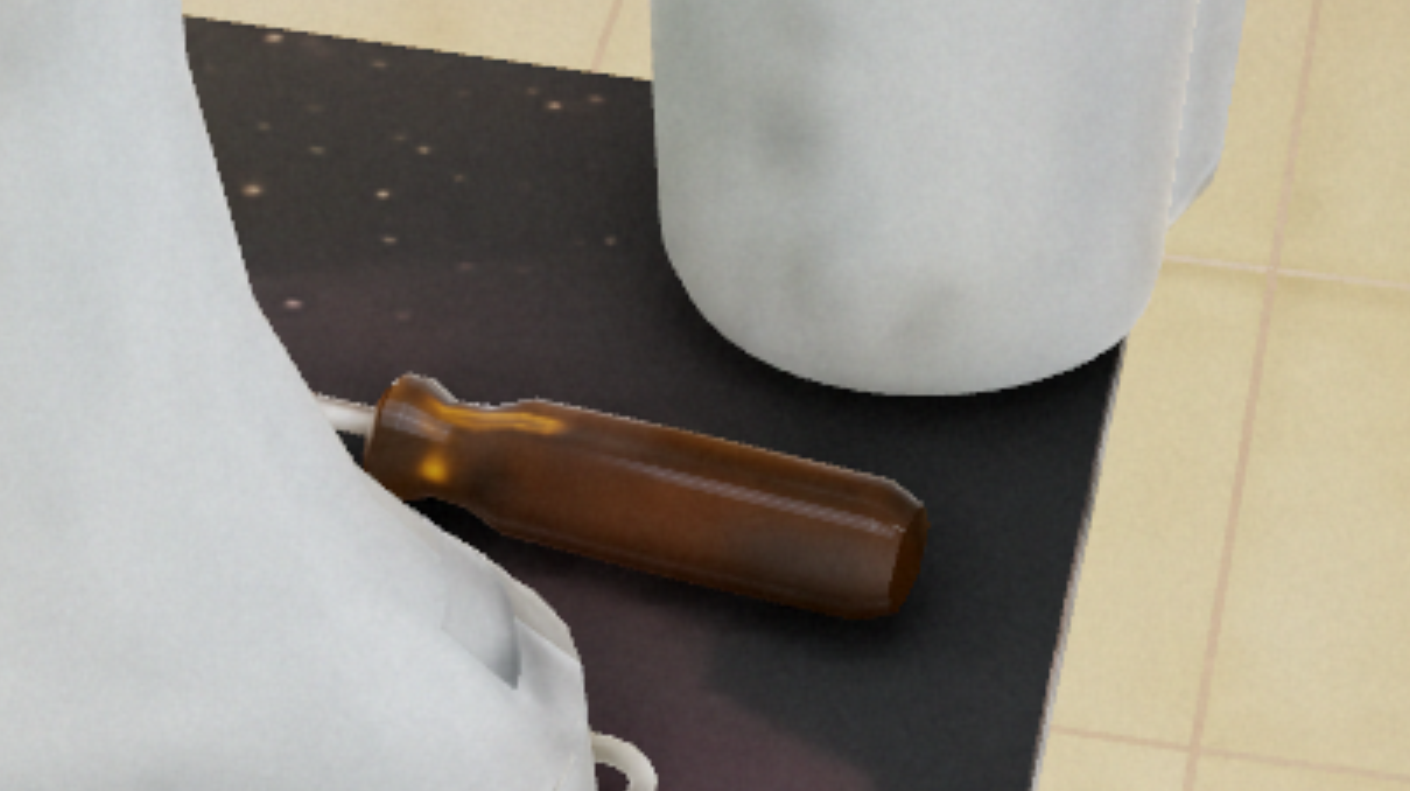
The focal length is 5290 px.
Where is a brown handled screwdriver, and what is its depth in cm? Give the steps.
Location: (718, 537)
Endpoints: (597, 559), (630, 420)
Apparent size = sqrt((630 - 597)^2 + (559 - 420)^2) = 143 px
Real size ≈ 2.4 cm
Distance from the camera = focal length * real size / apparent size = 5290 * 2.4 / 143 = 88.8 cm
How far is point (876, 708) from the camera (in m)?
0.880
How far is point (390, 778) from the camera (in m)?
0.804
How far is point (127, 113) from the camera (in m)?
0.722
